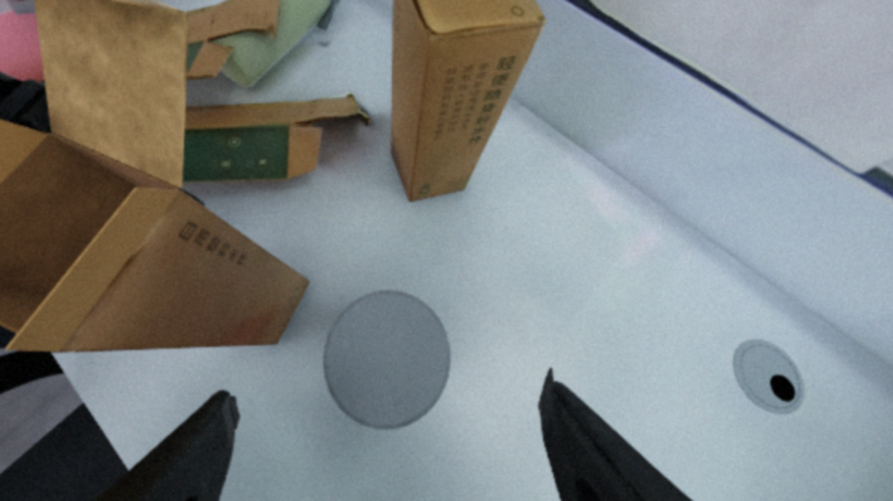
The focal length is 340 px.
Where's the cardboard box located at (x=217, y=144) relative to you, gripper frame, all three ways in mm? 170 mm to the left, 3 mm up and 264 mm forward.
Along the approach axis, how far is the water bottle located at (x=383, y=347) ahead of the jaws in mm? About 26 mm along the axis.
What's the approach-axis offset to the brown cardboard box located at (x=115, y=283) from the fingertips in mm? 33 mm forward.
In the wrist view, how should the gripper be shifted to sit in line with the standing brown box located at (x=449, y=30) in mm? Slide 27 mm to the right and 93 mm up.
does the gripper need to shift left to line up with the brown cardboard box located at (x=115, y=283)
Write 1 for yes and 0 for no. 1
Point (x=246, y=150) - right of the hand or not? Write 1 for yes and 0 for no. 0
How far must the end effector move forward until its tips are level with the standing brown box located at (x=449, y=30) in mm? Around 119 mm forward.
